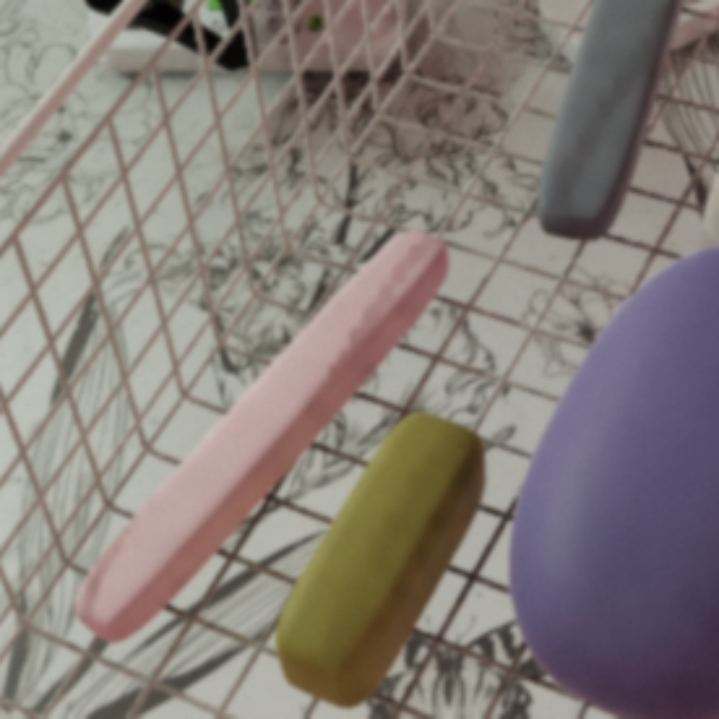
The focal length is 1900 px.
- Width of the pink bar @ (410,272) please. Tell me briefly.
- Somewhere near 14 millimetres.
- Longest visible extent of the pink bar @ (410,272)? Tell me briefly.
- 95 millimetres.
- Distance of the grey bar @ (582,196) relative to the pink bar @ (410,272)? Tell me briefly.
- About 35 millimetres apart.
